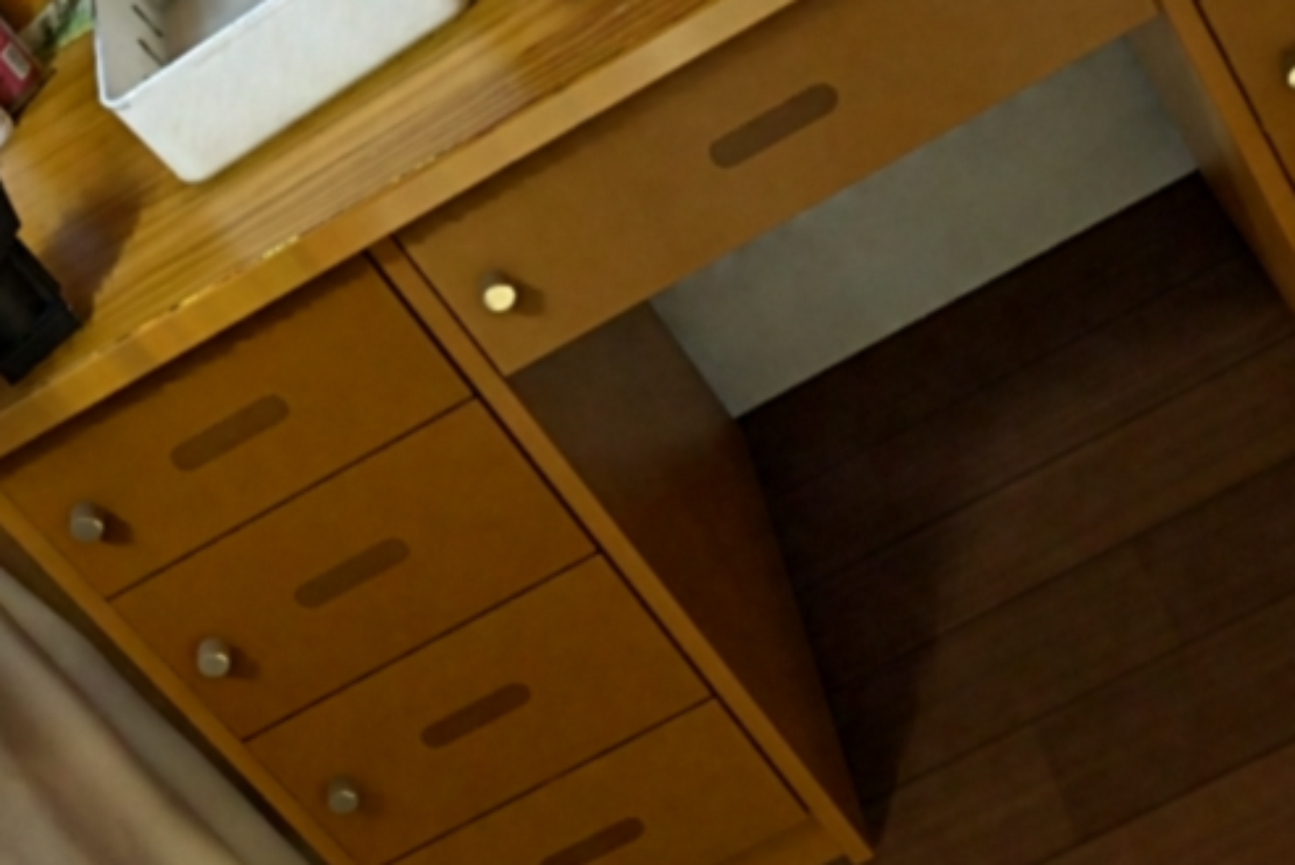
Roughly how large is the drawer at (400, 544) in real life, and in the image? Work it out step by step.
Actual span ≈ 30.3 cm
Endpoints: (178, 674), (538, 465)
Span in pixels = √((538 − 178)² + (674 − 465)²) = 416 px
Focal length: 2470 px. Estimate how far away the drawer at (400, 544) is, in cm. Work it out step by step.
Distance from the camera = focal length × actual span / span in pixels = 2470 × 30.3 / 416 = 179.9 cm
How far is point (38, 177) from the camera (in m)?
1.832
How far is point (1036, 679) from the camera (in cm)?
194.8
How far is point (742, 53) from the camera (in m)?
1.533
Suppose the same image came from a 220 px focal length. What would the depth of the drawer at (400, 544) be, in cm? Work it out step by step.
Distance from the camera = focal length × actual span / span in pixels = 220 × 30.3 / 416 = 16.0 cm
